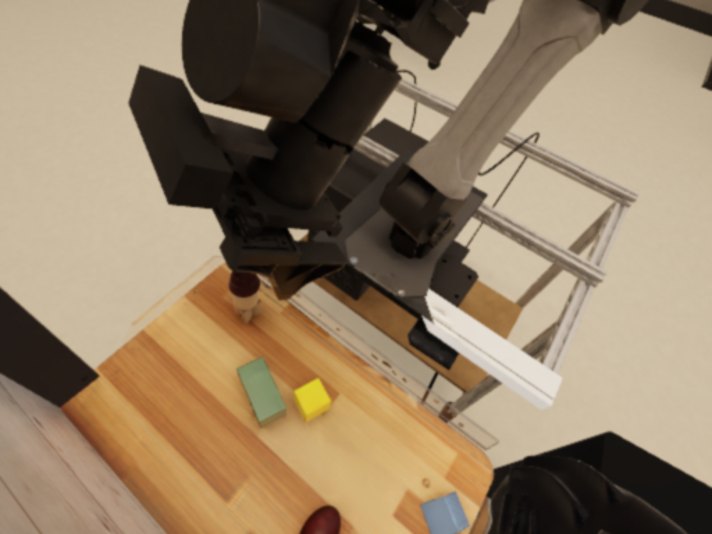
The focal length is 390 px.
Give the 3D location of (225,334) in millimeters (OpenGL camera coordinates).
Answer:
(-154, -79, -457)

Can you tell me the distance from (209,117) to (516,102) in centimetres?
29.7

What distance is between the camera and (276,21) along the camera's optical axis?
15.8 cm

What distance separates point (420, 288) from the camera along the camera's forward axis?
50.5 cm

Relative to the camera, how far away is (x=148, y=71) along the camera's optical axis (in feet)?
0.69

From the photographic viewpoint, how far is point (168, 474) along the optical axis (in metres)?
0.37

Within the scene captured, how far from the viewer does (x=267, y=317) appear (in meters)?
0.48

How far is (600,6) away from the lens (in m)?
0.33

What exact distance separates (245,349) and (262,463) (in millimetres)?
121

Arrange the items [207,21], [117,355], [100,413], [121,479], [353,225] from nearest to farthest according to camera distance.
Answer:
[207,21], [121,479], [100,413], [117,355], [353,225]

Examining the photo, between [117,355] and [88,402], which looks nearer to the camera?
[88,402]

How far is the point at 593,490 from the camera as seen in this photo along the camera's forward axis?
41.0cm

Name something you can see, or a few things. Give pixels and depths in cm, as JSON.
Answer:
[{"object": "green arch block", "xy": [266, 409], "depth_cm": 38.9}, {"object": "blue block", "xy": [447, 518], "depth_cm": 37.8}, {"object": "yellow cube", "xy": [310, 392], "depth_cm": 40.7}, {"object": "dark red egg", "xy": [326, 531], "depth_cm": 35.6}]

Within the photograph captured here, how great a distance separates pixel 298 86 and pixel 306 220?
0.10 meters

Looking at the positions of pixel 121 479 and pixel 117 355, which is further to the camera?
pixel 117 355

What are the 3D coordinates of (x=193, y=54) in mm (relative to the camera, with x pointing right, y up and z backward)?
(-76, 100, -177)

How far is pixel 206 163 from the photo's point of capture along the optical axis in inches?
7.23

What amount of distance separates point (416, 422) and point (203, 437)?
224 millimetres
